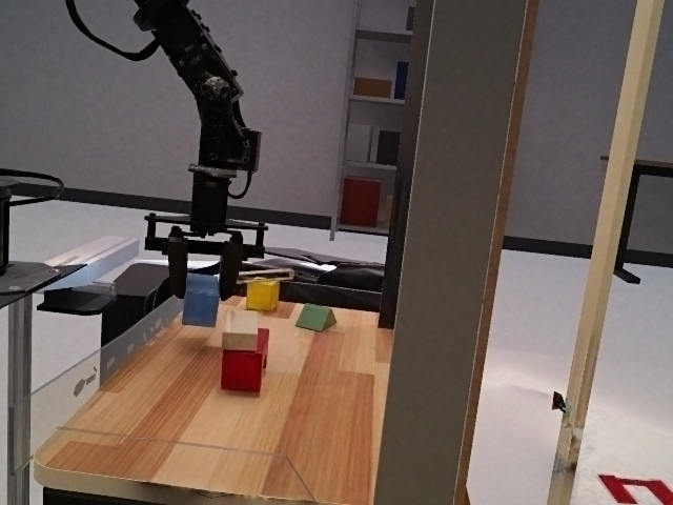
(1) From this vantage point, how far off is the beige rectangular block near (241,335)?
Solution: about 47.1 cm
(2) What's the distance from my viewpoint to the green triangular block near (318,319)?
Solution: about 64.9 cm
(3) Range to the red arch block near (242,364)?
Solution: about 47.4 cm
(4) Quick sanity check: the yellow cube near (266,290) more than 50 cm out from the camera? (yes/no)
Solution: yes
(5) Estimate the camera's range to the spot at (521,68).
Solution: about 30.5 cm
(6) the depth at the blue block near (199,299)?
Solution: about 53.2 cm
